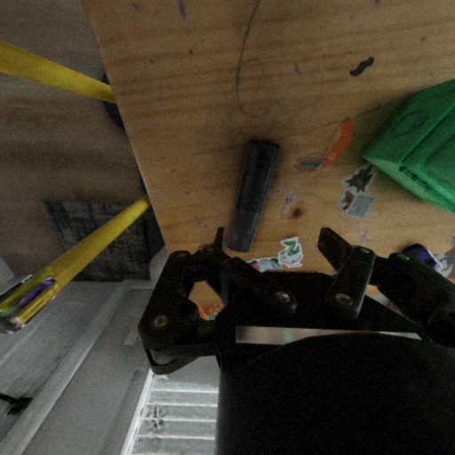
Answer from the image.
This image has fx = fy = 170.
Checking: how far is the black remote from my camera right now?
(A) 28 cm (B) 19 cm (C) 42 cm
B

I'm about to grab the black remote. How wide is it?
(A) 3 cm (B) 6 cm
A

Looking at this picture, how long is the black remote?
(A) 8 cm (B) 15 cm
B

